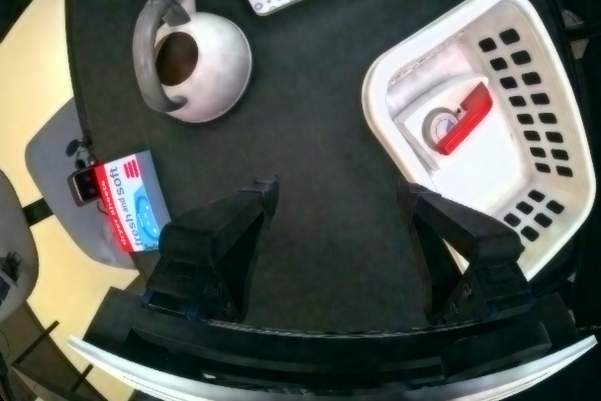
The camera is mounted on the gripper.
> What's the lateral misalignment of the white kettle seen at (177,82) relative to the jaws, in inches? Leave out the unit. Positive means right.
-7.1
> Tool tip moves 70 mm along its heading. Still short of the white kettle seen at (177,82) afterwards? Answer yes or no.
Yes.
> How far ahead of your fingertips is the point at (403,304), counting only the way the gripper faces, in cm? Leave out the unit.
6.4
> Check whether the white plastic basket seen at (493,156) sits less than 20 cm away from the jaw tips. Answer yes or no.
No.
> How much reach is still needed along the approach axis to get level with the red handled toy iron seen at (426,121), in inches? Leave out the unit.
4.9
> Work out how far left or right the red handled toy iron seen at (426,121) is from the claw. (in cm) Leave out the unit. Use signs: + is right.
+9.6
